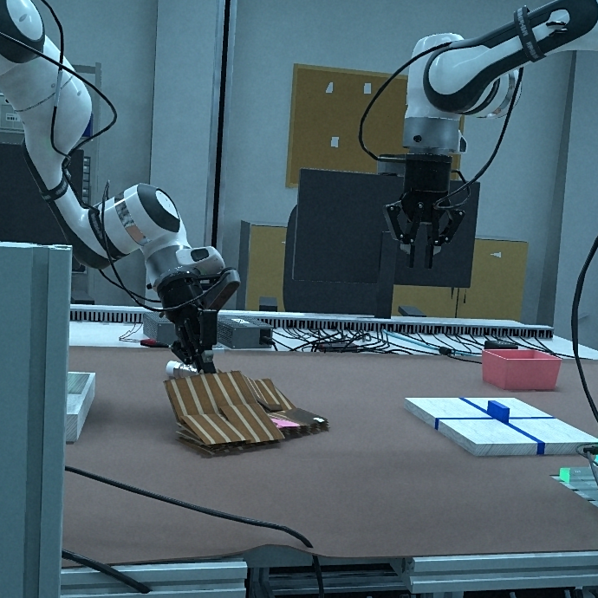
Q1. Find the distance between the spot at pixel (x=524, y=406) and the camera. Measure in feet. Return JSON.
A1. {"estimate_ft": 5.4}

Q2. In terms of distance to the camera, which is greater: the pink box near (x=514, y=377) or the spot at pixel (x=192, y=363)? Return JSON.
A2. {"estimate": "pink box near (x=514, y=377)"}

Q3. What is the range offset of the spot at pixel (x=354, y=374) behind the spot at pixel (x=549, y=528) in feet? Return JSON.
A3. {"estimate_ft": 2.8}

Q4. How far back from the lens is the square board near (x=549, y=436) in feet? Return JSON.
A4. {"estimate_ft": 4.8}

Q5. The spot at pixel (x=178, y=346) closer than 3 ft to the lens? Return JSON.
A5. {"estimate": false}

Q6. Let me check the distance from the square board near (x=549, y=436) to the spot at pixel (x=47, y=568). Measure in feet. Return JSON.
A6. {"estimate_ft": 3.3}

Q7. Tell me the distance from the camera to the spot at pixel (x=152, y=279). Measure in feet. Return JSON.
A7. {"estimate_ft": 4.9}

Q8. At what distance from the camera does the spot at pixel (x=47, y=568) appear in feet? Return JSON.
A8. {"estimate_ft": 2.1}

